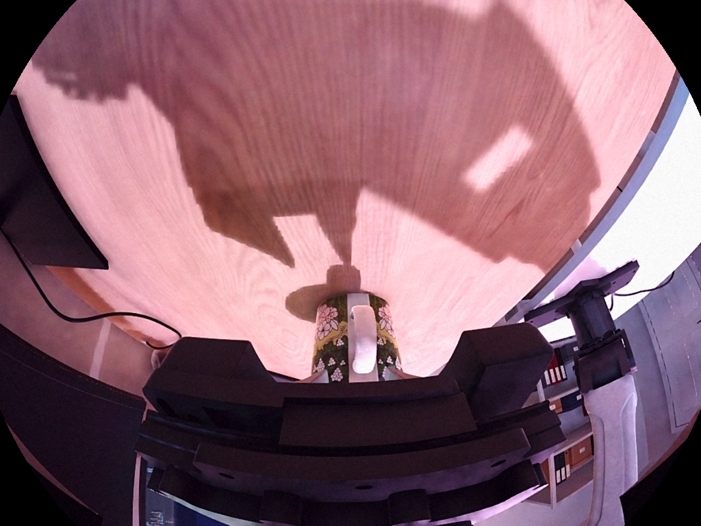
Query: In terms of distance from the camera, by what margin does the black cable at (x=91, y=318) exceed pixel (x=266, y=203)?
A: 0.9 in B: 3.9 in C: 1.9 in
Result: A
Query: Where along the depth axis is pixel (x=448, y=77), counting from the camera?
A: 25.3 in B: 6.5 in C: 12.9 in D: 3.3 in
Result: D
Query: Please compute the straight-line distance between pixel (x=113, y=177) and the black cable at (x=91, y=318).
A: 6.3 in B: 13.9 in
Result: A
Query: How much farther from the camera is pixel (x=383, y=172) than pixel (x=239, y=90)?
A: 1.6 in B: 3.1 in
Result: A
Query: please estimate depth for pixel (x=445, y=79)
A: 6.3 in B: 3.4 in
Result: B
Query: depth from camera for pixel (x=268, y=99)
A: 7.1 in B: 3.6 in
Result: B
Query: What's the z-distance of pixel (x=113, y=177) from the camera?
A: 6.4 in B: 4.2 in
Result: B
Query: need distance pixel (x=268, y=99) to pixel (x=445, y=79)
A: 1.0 in B: 1.7 in C: 2.9 in
Result: C
